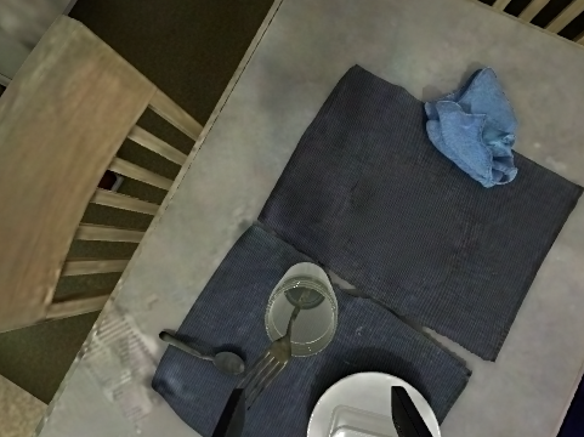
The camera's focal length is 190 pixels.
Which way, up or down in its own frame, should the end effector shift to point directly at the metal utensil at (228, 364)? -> down
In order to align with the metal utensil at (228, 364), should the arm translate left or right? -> left
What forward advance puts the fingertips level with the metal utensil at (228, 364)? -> roughly 18.4 cm
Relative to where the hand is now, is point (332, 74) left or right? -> right
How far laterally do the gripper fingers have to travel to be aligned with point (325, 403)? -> right 2.1 cm
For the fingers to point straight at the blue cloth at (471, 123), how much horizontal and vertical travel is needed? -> right 23.9 cm, up 25.9 cm
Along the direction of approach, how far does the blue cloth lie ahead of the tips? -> roughly 15.8 cm
